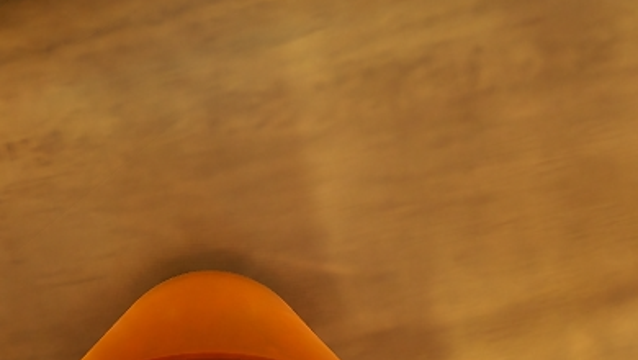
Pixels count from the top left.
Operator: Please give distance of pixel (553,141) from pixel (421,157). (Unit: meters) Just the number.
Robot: 0.037
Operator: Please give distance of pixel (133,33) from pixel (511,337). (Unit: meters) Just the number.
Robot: 0.138
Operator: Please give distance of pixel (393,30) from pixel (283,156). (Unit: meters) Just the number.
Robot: 0.046
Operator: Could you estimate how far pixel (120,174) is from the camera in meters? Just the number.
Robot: 0.143
